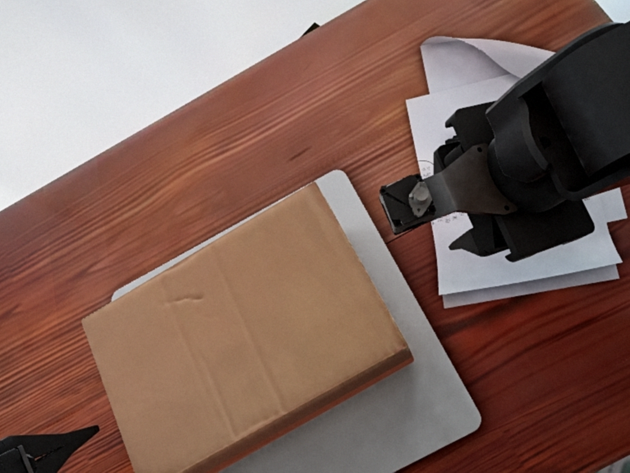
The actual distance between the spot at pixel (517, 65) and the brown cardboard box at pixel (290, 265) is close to thirty-one centimetres.
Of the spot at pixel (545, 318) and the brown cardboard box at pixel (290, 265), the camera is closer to the brown cardboard box at pixel (290, 265).
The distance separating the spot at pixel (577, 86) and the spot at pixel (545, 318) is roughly twenty-seven centimetres.
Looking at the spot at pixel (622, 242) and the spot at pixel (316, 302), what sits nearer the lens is the spot at pixel (316, 302).
